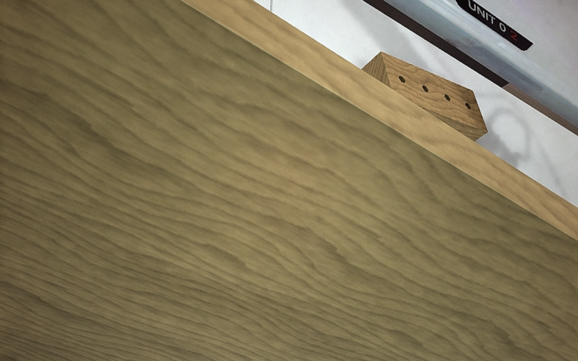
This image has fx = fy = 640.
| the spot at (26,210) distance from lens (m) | 0.15 |
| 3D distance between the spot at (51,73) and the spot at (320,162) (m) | 0.05 |
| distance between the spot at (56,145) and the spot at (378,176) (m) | 0.07 |
